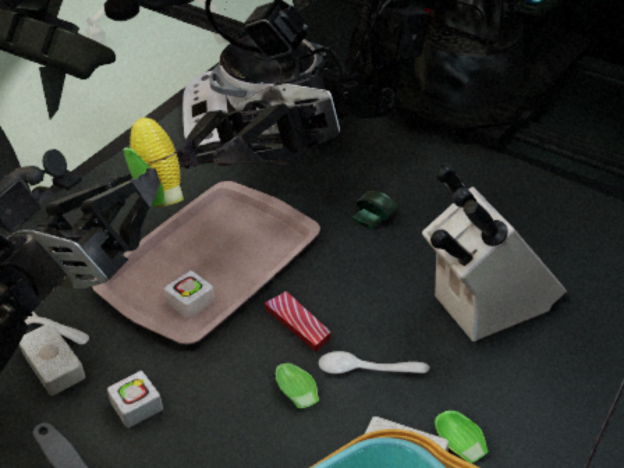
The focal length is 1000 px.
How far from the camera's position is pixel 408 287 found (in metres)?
1.034

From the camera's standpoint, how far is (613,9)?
126.0cm

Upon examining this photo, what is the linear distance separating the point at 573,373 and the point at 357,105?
33.5 cm

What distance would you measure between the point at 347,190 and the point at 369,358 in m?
0.256

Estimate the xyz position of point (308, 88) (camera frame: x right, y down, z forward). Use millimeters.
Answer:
(-3, -137, 937)

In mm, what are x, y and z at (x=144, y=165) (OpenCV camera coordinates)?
(-145, -60, 863)

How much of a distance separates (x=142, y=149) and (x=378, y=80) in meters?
0.269

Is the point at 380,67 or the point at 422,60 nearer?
the point at 380,67

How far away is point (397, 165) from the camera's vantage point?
3.890ft

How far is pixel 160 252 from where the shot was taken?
42.79 inches

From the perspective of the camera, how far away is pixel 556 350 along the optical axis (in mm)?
962

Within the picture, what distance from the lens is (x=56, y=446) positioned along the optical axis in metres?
0.859

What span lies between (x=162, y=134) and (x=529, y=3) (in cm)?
63.7

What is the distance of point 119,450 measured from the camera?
898mm

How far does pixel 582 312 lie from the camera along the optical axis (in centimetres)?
99.7

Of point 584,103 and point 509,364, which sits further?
point 584,103

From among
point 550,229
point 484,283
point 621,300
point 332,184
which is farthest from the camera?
point 332,184

